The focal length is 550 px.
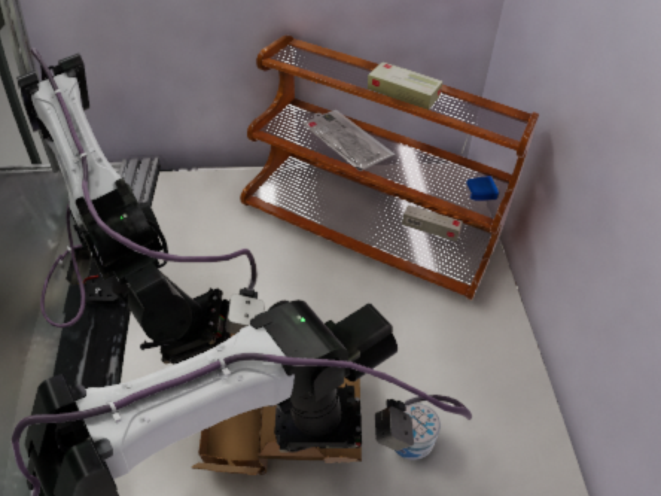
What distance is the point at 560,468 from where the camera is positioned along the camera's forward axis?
74.1cm

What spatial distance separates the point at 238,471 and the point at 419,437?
247 millimetres

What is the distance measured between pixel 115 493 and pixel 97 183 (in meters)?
0.338

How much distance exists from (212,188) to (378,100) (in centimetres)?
44.8

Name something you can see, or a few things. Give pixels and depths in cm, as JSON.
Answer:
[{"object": "brown wooden shelf rack", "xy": [308, 195], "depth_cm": 109.1}, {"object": "clear plastic package", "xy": [344, 142], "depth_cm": 98.2}]

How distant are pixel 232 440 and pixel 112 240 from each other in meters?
0.373

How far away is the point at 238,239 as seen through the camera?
3.429 ft

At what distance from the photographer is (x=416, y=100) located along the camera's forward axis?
2.752 feet

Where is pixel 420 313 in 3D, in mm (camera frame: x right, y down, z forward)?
(154, 115, 938)

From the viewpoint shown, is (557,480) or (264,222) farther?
(264,222)

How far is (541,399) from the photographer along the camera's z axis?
82.0 cm

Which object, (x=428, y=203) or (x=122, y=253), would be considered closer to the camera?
(x=122, y=253)

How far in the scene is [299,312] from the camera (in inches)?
19.89

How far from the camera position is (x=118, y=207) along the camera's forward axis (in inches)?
22.78

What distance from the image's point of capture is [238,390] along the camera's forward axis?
1.443 feet

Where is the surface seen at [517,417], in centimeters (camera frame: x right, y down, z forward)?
(28.5, 27.6, 80.3)

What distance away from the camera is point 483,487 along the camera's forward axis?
0.732 m

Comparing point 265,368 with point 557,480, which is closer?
point 265,368
